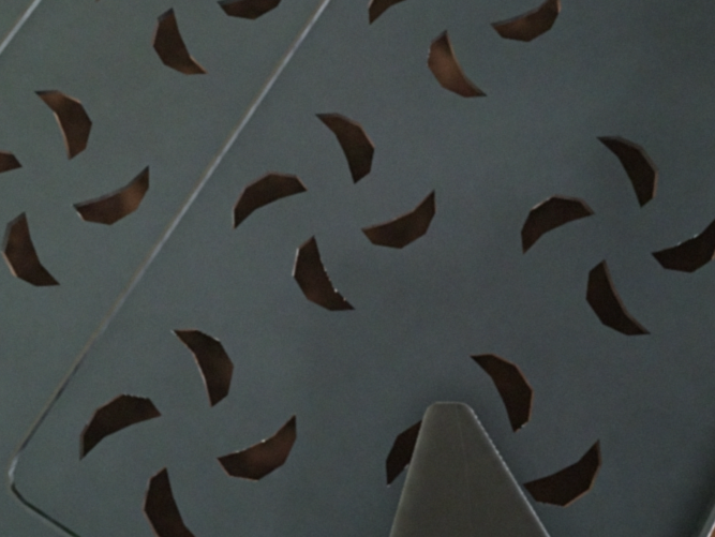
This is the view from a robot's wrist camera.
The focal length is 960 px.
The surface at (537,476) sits 13.9 cm from the camera.
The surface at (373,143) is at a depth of 14.9 cm.
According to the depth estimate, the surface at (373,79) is 15.1 cm from the camera.
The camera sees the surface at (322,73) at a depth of 15.1 cm.
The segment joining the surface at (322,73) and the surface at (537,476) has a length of 7.0 cm.
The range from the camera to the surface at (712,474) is 13.9 cm.
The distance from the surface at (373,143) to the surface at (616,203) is 3.9 cm.
